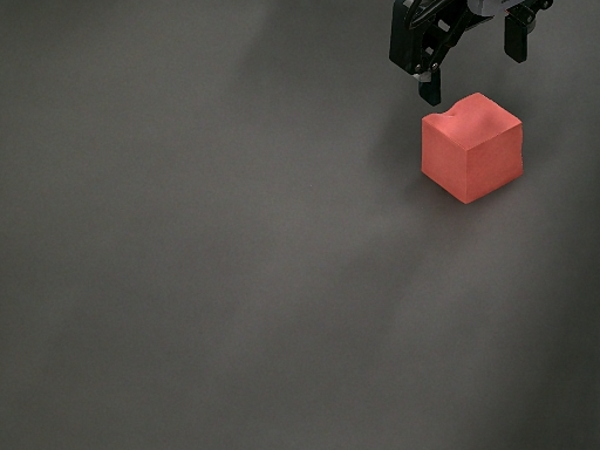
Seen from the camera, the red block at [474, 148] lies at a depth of 1.67 m.
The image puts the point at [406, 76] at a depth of 1.84 m.
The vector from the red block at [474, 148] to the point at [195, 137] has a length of 0.27 m.
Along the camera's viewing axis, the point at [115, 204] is 1.72 m out.
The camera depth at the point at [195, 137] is 1.79 m.
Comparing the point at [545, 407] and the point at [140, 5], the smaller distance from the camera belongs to the point at [545, 407].
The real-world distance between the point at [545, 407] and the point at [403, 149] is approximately 0.33 m.
